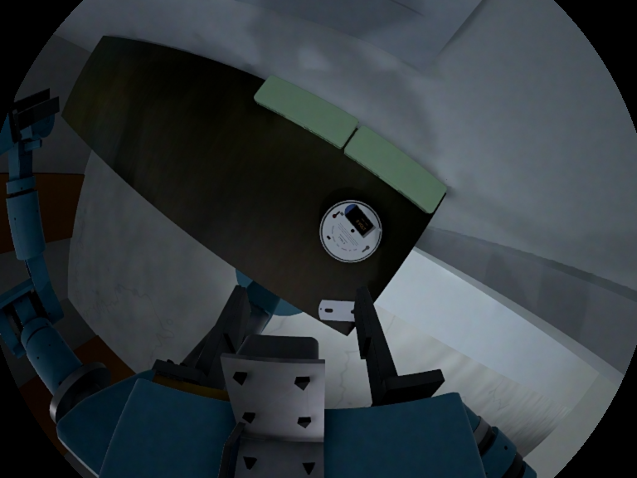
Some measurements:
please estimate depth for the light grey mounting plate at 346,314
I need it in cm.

42.5

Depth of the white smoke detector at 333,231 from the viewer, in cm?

37.0

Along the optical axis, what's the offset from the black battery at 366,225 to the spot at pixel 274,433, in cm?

-31.4

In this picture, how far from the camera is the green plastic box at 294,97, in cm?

34.3

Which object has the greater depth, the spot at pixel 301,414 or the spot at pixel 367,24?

spot at pixel 367,24

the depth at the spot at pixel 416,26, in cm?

10.1

